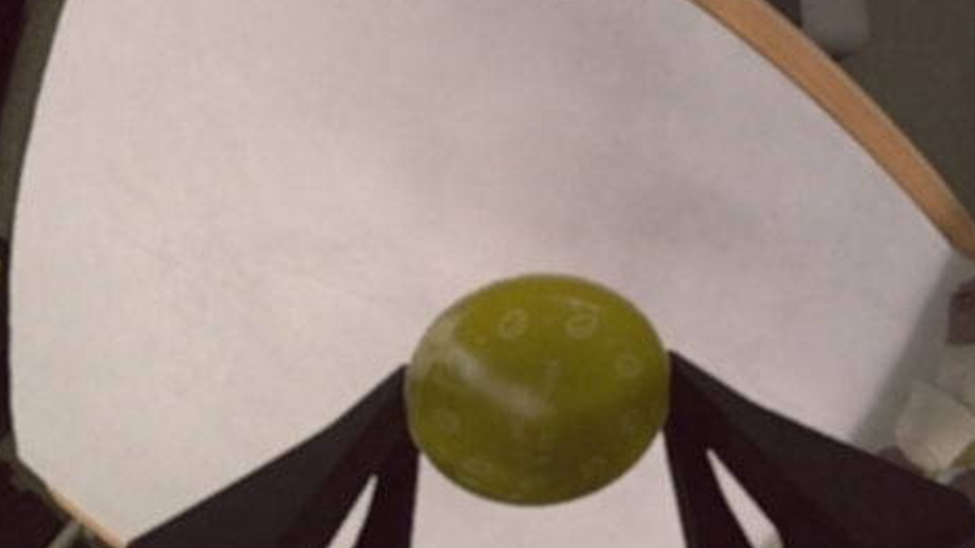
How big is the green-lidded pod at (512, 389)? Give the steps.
Real size ≈ 5.5 cm
Opposite edges: (404, 389), (669, 389)
Size in the image = 669 - 404 = 265 px
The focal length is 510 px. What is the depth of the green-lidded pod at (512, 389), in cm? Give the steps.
Depth = focal length * real size / size in the image = 510 * 5.5 / 265 = 10.6 cm
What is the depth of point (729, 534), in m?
0.082
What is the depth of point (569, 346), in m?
0.096
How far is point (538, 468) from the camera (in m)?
0.101
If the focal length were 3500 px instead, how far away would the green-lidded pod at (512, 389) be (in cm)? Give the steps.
Depth = focal length * real size / size in the image = 3500 * 5.5 / 265 = 72.6 cm
